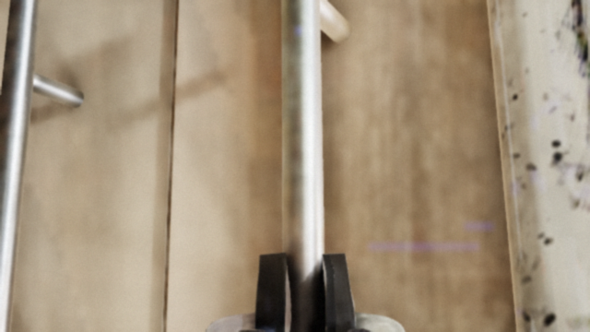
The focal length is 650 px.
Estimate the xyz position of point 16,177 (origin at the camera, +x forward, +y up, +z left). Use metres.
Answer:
(0.252, -0.004, 0.109)

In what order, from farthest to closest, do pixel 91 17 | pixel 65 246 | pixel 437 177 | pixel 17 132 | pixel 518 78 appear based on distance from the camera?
pixel 91 17
pixel 65 246
pixel 17 132
pixel 437 177
pixel 518 78

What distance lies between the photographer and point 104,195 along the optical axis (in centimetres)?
27.4

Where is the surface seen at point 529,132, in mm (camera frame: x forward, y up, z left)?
(159, 8, -58)

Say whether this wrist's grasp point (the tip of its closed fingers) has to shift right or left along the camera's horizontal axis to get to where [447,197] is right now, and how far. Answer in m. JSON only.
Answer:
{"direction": "right", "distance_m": 0.045}

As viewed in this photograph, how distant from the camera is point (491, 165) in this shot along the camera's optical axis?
0.645 feet

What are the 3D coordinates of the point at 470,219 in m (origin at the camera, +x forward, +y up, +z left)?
(0.196, -0.016, -0.053)

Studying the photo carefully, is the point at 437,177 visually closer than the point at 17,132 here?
Yes

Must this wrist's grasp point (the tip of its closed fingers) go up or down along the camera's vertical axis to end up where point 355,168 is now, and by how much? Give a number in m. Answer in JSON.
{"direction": "up", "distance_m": 0.033}

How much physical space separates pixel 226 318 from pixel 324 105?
0.10 meters

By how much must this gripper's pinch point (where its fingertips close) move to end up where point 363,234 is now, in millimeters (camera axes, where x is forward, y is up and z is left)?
(25, 11, -20)

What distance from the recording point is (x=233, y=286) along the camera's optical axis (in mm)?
230

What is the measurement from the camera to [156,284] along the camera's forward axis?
25.1cm

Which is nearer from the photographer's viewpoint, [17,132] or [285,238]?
[285,238]

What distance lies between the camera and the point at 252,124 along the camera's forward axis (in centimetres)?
24.1

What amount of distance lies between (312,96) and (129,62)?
0.406ft

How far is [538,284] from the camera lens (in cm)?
15.1

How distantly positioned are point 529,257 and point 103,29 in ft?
0.71

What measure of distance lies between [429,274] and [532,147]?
5.8 cm

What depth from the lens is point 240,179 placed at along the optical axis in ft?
0.78

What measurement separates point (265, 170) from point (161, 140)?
55mm

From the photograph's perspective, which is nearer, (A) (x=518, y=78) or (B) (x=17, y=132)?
(A) (x=518, y=78)

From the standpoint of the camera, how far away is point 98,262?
268mm

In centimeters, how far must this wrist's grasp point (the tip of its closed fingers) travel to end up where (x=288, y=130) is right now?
4.4

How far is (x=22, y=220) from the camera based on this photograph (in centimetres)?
29.4

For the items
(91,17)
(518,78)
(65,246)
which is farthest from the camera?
(91,17)

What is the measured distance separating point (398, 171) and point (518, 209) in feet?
0.18
